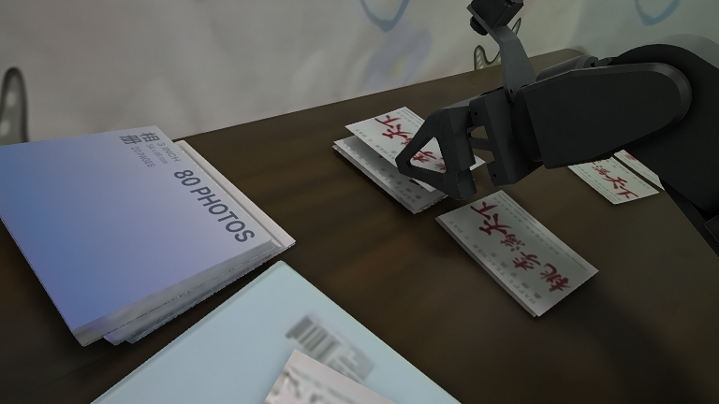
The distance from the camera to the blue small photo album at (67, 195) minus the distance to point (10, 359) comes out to 35 mm.
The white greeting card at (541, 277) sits 319 mm from the camera.
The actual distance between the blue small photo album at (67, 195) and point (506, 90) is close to 292 mm.
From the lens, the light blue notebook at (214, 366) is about 205 mm away.
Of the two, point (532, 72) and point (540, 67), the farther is point (540, 67).
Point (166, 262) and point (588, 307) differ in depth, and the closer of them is point (166, 262).
